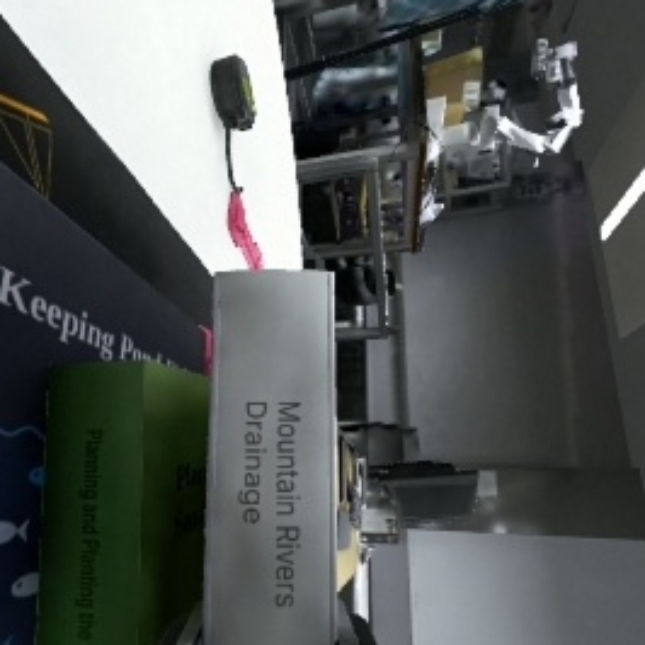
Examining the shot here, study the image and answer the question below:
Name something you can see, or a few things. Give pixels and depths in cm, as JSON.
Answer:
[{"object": "black tape measure", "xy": [224, 88], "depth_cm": 52.2}, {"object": "white book", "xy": [263, 374], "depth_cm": 12.9}]

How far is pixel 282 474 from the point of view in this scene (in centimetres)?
12.1

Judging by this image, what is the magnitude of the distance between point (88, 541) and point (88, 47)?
315mm

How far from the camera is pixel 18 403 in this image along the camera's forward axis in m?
0.147

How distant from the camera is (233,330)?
13.2 centimetres

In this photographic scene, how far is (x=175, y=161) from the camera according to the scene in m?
0.419

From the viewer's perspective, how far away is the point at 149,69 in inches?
15.17

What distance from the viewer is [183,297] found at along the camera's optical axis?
401mm

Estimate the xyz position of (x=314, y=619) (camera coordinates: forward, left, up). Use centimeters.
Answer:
(11.0, 0.4, -8.4)

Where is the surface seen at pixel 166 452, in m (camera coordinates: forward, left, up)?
(0.168, 0.068, -0.056)

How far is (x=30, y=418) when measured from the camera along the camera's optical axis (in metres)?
0.152

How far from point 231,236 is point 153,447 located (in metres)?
0.423

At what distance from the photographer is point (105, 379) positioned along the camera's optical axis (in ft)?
0.523

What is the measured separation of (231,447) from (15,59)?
0.813 ft
